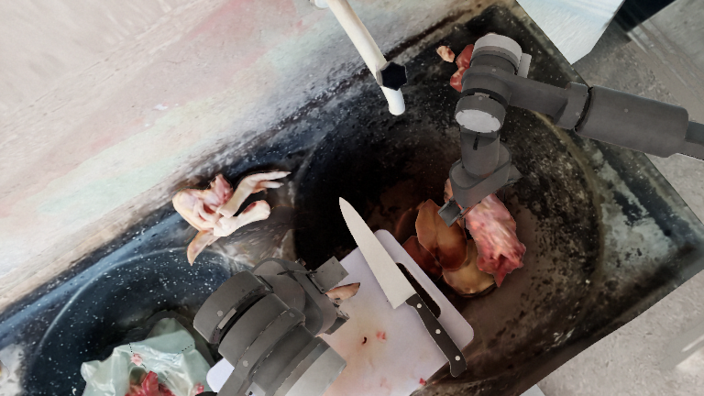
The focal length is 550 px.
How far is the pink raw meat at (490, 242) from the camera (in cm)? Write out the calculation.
Real size ~ 7.6 cm
Endpoints: (477, 251), (515, 226)
Apparent size = sqrt((515 - 477)**2 + (251 - 226)**2) = 45 px
Distance from the camera = focal length * real size / apparent size = 550 * 7.6 / 45 = 92.9 cm
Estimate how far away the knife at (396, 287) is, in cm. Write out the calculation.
Real size ~ 3.9 cm
Endpoints: (386, 296), (407, 279)
Apparent size = sqrt((407 - 386)**2 + (296 - 279)**2) = 27 px
Distance from the camera = focal length * real size / apparent size = 550 * 3.9 / 27 = 79.4 cm
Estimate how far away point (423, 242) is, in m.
0.960
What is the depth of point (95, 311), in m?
0.870
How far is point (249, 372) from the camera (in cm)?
36.6
